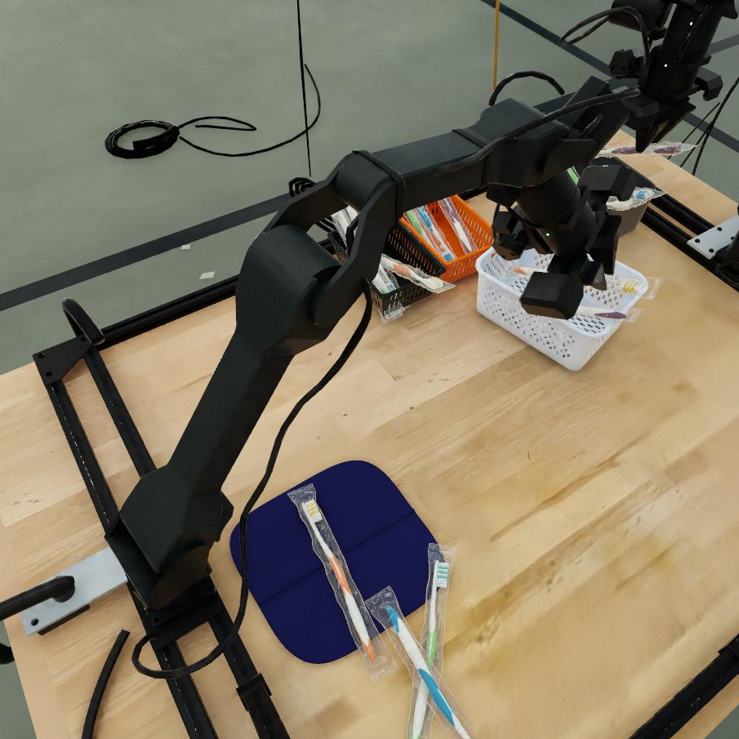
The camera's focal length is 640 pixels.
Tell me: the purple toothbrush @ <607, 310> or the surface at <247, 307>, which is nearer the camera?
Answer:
the surface at <247, 307>
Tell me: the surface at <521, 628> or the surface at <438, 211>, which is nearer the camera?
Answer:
the surface at <521, 628>
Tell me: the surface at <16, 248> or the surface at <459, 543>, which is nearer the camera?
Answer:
the surface at <459, 543>
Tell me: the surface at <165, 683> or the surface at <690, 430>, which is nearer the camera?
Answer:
the surface at <165, 683>
